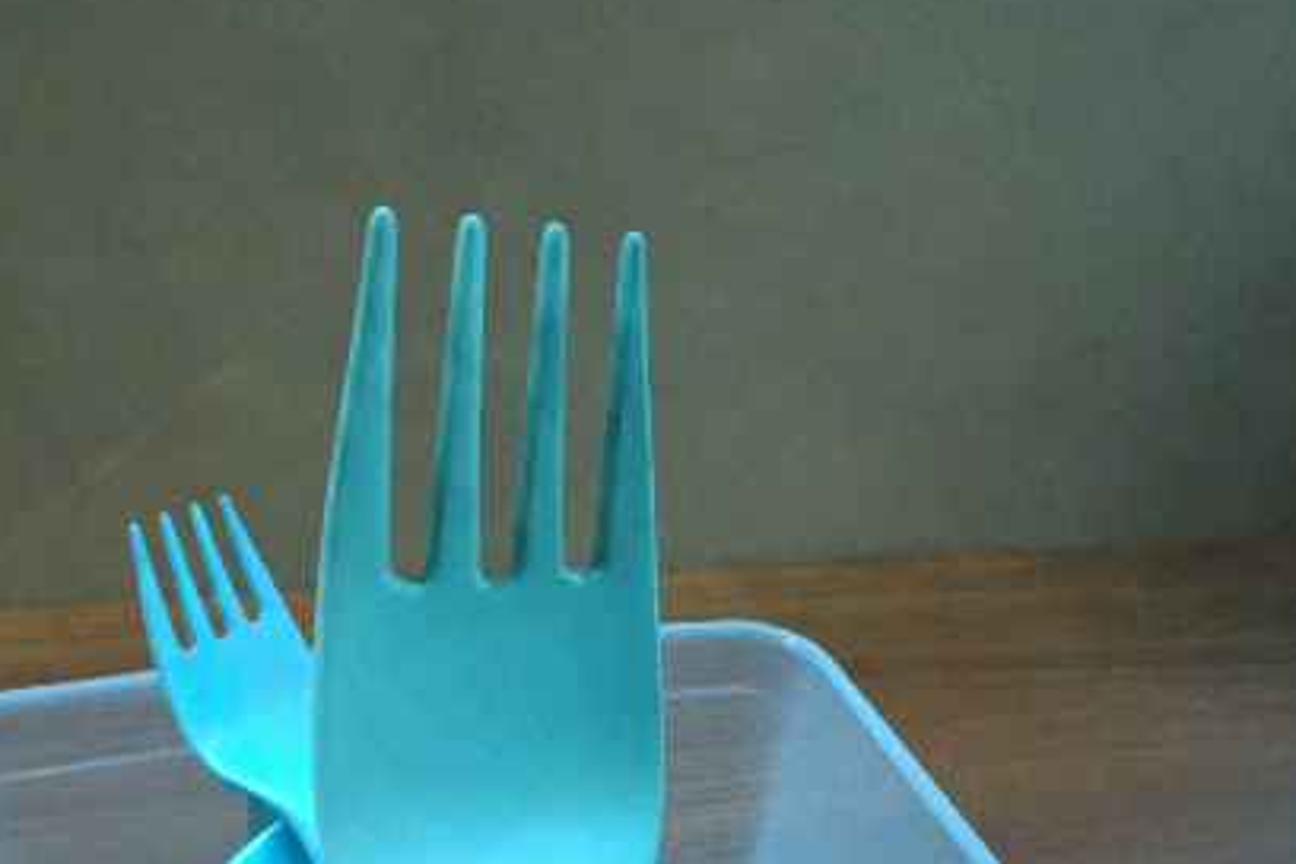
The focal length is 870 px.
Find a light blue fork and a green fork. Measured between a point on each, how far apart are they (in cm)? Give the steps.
Light blue fork: pixel (236, 690), depth ≈ 15.7 cm
Green fork: pixel (528, 824), depth ≈ 6.5 cm
Offset in the image plane ≈ 6.9 cm
Depth offset = 15.7 - 6.5 = 9.2 cm
Distance = sqrt(offset in the image plane^2 + depth offset^2) = sqrt(6.9^2 + 9.2^2) = 11.5 cm
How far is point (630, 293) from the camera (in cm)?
5.6
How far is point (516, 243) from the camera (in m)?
0.353
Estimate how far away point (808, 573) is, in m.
0.448
